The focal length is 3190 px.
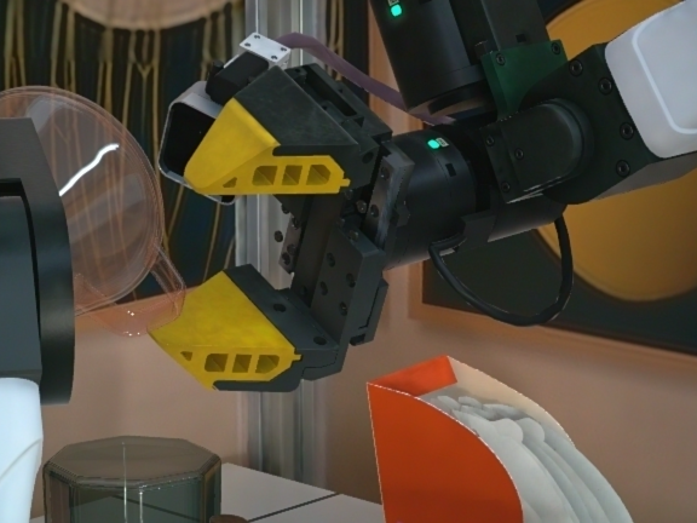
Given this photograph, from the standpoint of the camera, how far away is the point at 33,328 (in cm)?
91.0

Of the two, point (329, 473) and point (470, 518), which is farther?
point (329, 473)

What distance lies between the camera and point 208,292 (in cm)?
140.3

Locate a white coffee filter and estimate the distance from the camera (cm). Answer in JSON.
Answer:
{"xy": [564, 495], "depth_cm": 164.1}

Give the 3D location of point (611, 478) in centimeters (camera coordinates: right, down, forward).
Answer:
(15.3, 12.6, 185.8)

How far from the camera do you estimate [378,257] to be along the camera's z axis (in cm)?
137.2

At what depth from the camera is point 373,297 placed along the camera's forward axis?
1.390 metres

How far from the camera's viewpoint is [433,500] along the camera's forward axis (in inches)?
65.47

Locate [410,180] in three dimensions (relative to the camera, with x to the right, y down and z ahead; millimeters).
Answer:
(27, -35, 1386)

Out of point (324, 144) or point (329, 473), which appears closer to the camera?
point (324, 144)

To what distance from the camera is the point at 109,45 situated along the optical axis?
1.875 m

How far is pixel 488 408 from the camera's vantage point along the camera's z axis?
1669mm

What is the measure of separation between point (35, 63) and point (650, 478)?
0.427m

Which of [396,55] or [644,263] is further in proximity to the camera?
[644,263]

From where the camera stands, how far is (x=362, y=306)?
138.7cm

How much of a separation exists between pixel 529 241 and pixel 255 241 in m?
0.192

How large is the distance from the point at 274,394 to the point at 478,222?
1.960 feet

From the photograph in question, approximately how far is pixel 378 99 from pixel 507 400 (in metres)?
0.312
